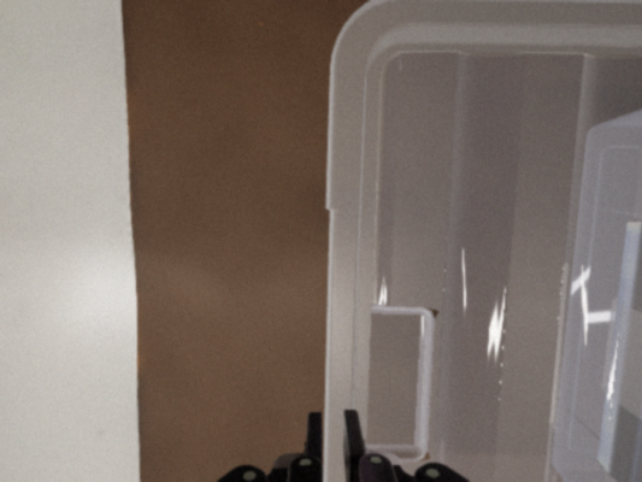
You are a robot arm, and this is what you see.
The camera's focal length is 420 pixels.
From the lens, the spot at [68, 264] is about 39.8 centimeters away.
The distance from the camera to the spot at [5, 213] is 39.1 centimeters.
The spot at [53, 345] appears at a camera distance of 40.8 centimeters.
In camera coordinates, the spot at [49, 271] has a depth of 39.9 centimeters.
